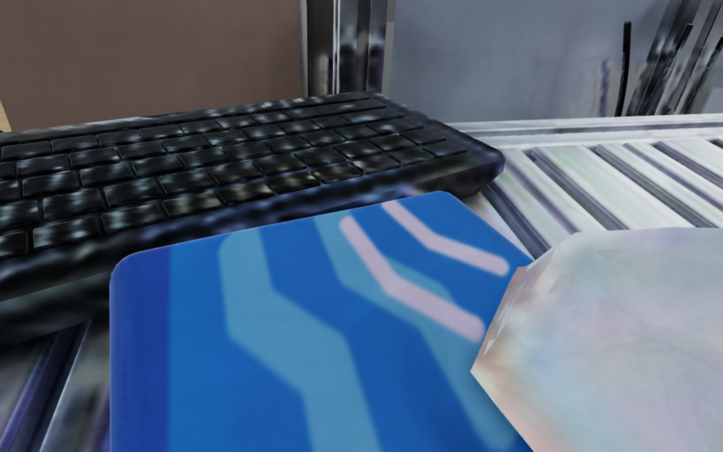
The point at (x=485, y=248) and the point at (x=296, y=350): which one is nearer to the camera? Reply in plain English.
The point at (x=296, y=350) is nearer the lens.
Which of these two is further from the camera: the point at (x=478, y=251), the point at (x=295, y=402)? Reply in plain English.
That would be the point at (x=478, y=251).
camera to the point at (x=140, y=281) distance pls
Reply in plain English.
Approximately 9 cm.
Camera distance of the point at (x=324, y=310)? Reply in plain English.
Depth: 9 cm.
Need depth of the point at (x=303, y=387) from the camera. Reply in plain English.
The point at (x=303, y=387) sits about 7 cm away.
